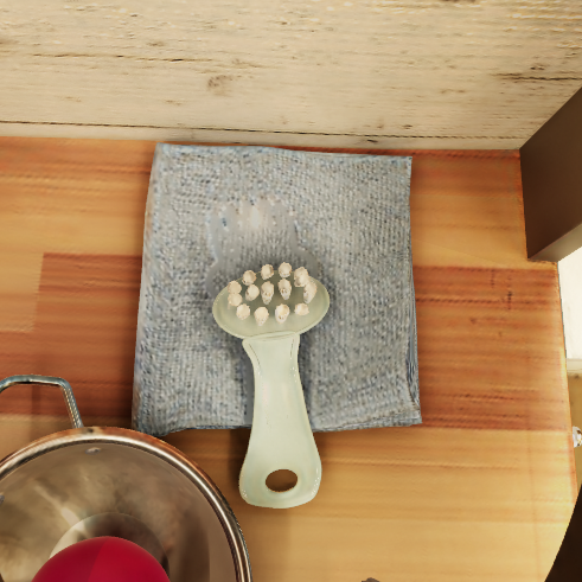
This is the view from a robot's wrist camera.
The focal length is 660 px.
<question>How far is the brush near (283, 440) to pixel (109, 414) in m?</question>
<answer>0.06</answer>
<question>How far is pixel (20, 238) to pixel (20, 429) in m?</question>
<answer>0.07</answer>
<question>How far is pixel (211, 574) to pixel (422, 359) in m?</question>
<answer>0.10</answer>
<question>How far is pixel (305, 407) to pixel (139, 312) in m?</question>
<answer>0.07</answer>
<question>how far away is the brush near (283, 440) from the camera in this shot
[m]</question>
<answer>0.23</answer>
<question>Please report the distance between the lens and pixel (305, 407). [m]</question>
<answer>0.23</answer>
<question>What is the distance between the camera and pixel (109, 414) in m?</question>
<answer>0.24</answer>
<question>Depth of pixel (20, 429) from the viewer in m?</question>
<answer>0.24</answer>
